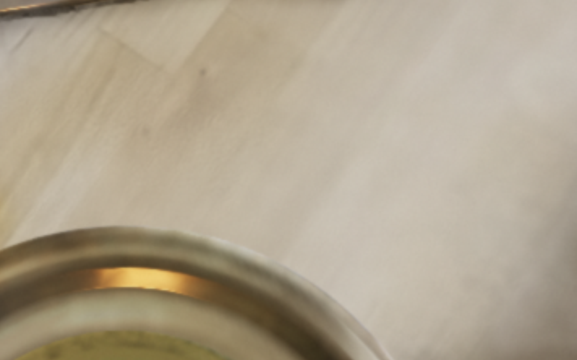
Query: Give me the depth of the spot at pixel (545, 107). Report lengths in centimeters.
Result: The spot at pixel (545, 107) sits about 35.2 cm away.
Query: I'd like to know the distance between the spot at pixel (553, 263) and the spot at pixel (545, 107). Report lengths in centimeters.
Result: About 5.4 cm apart.
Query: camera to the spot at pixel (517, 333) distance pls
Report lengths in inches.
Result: Its depth is about 12.9 in.
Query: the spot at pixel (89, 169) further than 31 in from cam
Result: no
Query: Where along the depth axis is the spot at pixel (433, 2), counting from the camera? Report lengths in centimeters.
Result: It's about 36.1 cm away.
